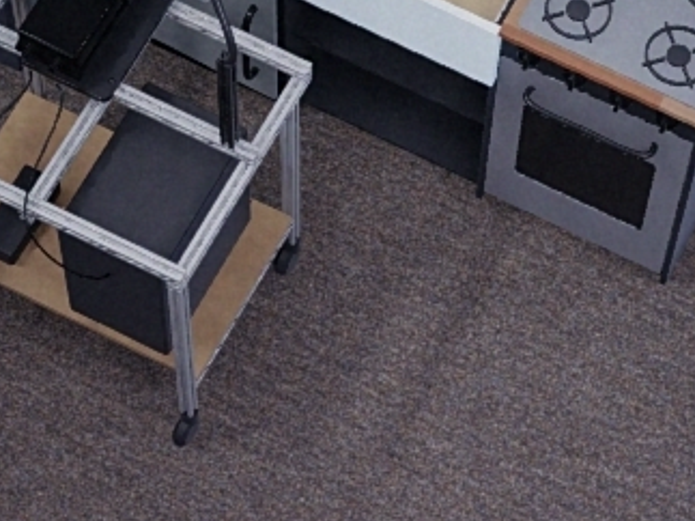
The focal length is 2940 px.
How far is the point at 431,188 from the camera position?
4.444m

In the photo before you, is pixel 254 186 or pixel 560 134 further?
pixel 254 186

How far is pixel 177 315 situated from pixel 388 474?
0.499 meters

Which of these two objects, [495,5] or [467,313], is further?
[467,313]

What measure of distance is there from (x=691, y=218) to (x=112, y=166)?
89.2 cm

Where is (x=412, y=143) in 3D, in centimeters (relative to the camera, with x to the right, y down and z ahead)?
(9.8, -17.7, 444.3)

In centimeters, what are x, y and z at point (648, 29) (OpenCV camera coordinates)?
(40.6, -31.2, 395.5)

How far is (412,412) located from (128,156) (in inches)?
24.42

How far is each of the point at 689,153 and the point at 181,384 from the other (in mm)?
775

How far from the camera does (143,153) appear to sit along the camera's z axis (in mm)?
3964

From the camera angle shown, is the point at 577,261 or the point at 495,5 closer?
the point at 495,5

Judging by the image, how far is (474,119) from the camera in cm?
427.8

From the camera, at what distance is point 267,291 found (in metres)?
4.366

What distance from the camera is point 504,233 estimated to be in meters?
4.413

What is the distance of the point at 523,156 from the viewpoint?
4.260 m

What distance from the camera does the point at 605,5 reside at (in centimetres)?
396.9

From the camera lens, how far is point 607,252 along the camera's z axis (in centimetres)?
440.2
